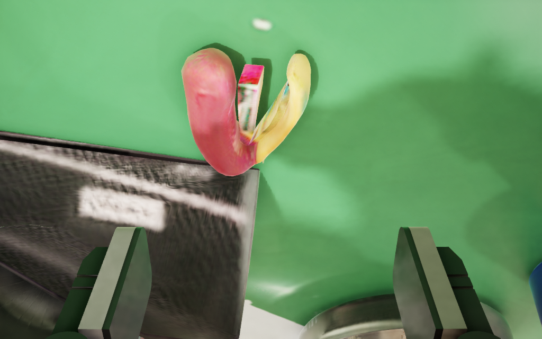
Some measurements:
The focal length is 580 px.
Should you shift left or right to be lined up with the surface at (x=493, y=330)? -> right
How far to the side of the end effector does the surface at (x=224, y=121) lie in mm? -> 18 millimetres left
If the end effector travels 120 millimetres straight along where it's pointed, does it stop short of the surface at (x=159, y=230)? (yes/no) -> no
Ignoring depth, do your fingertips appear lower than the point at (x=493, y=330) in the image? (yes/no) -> no
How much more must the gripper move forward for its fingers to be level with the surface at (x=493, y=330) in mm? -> roughly 145 millimetres
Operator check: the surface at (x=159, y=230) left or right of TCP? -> left
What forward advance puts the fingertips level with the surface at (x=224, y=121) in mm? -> roughly 73 millimetres
